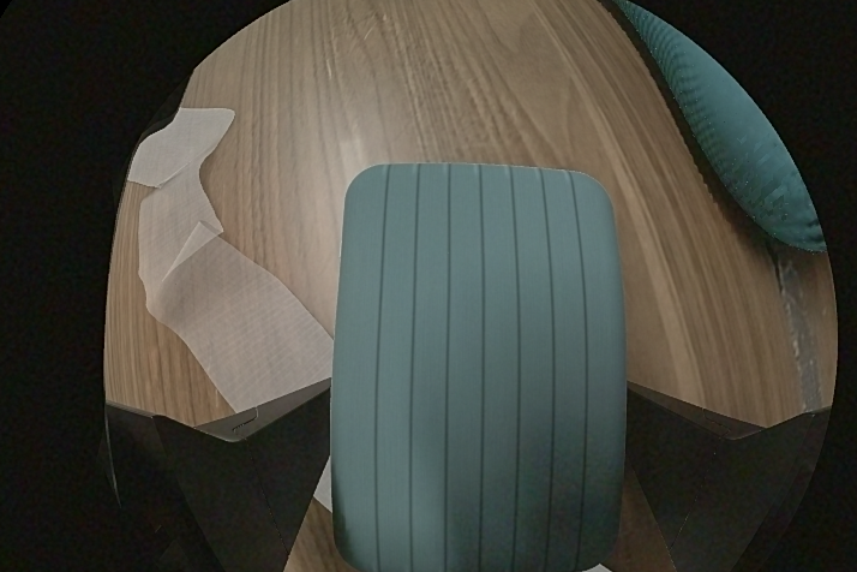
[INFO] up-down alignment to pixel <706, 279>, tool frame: 1.3 inches up
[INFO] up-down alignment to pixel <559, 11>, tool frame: 7.0 inches up
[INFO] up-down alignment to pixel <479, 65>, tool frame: 5.1 inches up
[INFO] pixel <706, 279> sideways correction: 3.9 inches to the right
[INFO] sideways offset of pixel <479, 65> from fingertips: 0.1 inches to the right
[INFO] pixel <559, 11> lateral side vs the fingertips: right
